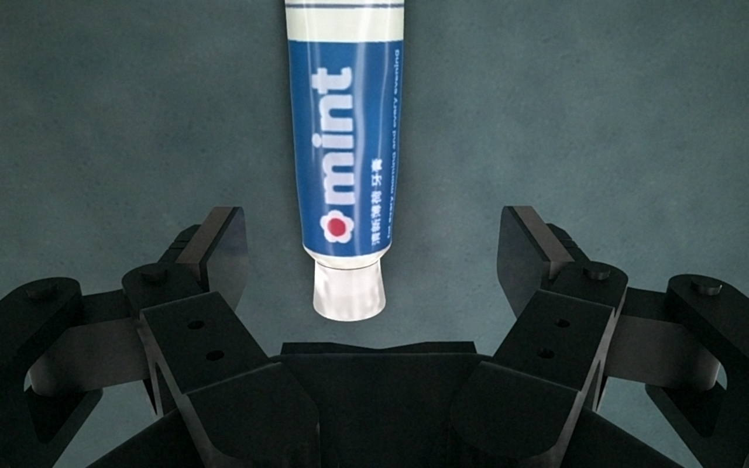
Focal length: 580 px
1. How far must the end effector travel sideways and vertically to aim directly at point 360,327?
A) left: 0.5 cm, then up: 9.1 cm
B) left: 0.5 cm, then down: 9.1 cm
B
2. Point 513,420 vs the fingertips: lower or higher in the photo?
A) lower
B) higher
A
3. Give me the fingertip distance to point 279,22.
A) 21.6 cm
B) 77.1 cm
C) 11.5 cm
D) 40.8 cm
C
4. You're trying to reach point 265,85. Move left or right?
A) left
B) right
A
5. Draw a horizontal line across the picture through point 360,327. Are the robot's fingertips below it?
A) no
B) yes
A
